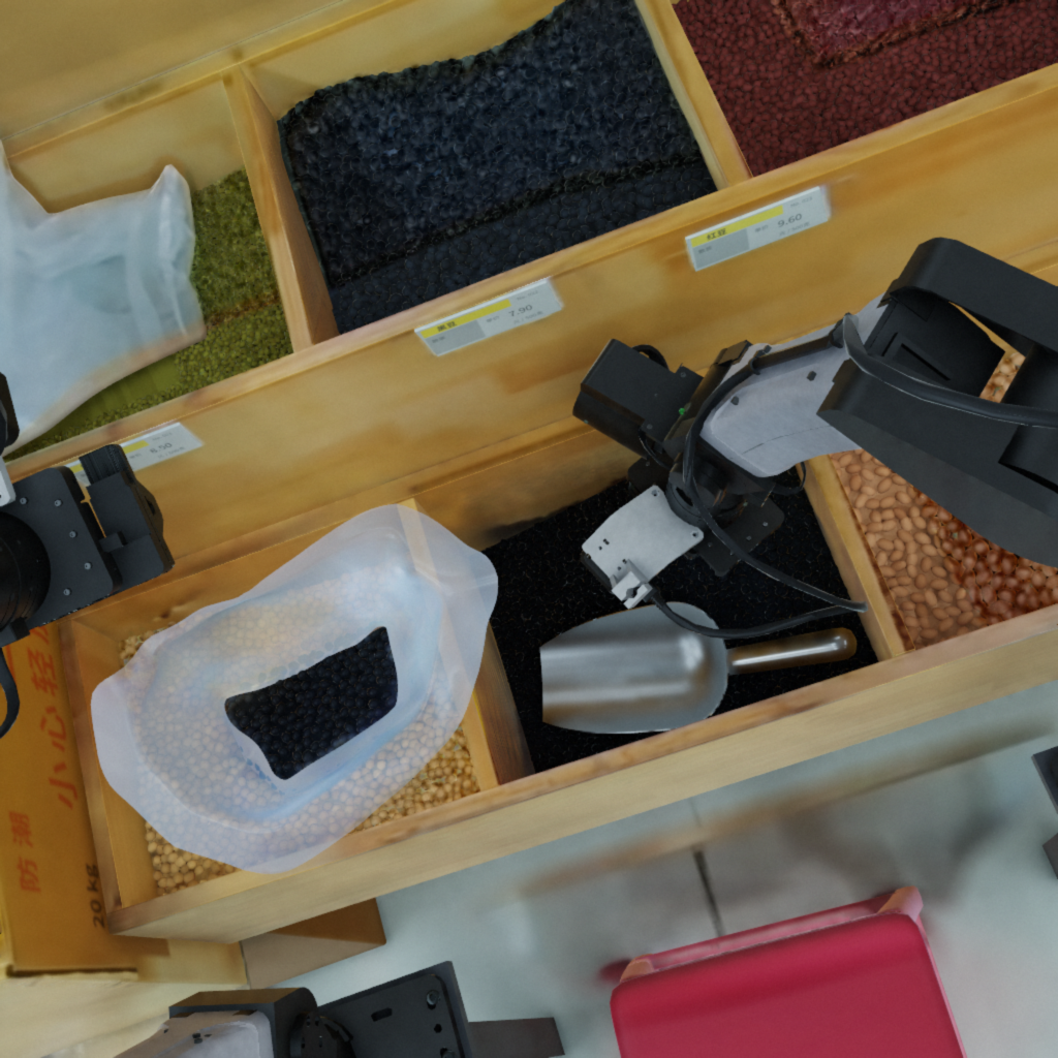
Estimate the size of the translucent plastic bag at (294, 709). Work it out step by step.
Real size: about 30.5 cm
Endpoints: (132, 805), (497, 590)
Size in pixels = sqrt((497 - 132)^2 + (805 - 590)^2) = 424 px
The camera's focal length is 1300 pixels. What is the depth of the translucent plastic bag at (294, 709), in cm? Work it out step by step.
Depth = focal length * real size / size in pixels = 1300 * 30.5 / 424 = 93.5 cm
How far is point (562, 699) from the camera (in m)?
1.073
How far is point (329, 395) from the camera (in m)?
0.872
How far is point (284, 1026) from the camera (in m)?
0.752
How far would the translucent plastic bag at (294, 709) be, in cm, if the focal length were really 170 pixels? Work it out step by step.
Depth = focal length * real size / size in pixels = 170 * 30.5 / 424 = 12.2 cm
